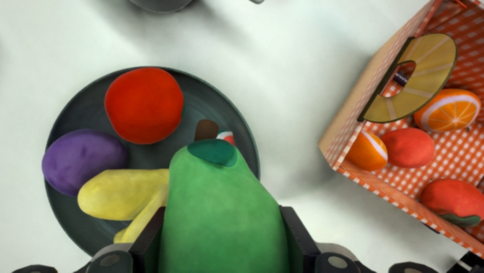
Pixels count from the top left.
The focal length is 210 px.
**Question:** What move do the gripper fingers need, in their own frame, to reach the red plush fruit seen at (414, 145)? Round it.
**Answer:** 0.21 metres right / 0.02 metres up / 0.12 metres forward.

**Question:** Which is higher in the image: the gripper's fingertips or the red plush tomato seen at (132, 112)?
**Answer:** The red plush tomato seen at (132, 112).

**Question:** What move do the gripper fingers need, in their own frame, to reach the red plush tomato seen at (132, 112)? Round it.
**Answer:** 0.09 metres left / 0.06 metres up / 0.08 metres forward.

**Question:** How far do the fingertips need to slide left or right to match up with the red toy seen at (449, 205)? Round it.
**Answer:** 0.26 metres right.

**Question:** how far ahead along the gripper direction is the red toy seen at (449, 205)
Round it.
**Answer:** 0.13 metres.

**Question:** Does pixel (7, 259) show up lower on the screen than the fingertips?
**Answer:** Yes.

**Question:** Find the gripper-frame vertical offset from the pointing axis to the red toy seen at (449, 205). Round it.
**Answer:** 0.05 metres down.

